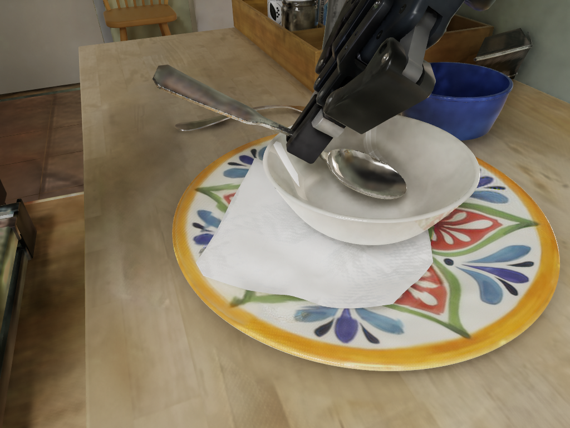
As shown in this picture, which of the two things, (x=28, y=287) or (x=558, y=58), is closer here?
(x=28, y=287)

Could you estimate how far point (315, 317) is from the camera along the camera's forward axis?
9.50 inches

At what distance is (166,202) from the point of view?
36.0 cm

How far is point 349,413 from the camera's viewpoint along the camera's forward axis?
214mm

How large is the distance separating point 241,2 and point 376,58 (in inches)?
23.68

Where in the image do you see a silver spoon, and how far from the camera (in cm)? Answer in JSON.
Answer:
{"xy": [362, 170], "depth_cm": 31.9}

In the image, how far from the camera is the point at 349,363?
216 millimetres

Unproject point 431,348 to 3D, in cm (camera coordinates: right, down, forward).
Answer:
(7.5, 6.9, 22.2)

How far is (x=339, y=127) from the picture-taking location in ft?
0.855

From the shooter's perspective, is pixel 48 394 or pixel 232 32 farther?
pixel 232 32

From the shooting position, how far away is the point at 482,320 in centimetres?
23.6

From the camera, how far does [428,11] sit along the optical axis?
208mm

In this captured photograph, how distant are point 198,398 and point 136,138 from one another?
31.1 cm

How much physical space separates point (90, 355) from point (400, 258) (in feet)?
0.647

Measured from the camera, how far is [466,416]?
0.211m

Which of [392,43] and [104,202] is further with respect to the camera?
[104,202]

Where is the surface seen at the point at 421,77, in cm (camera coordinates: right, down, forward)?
(6.4, -6.4, 20.2)

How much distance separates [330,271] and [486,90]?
0.320m
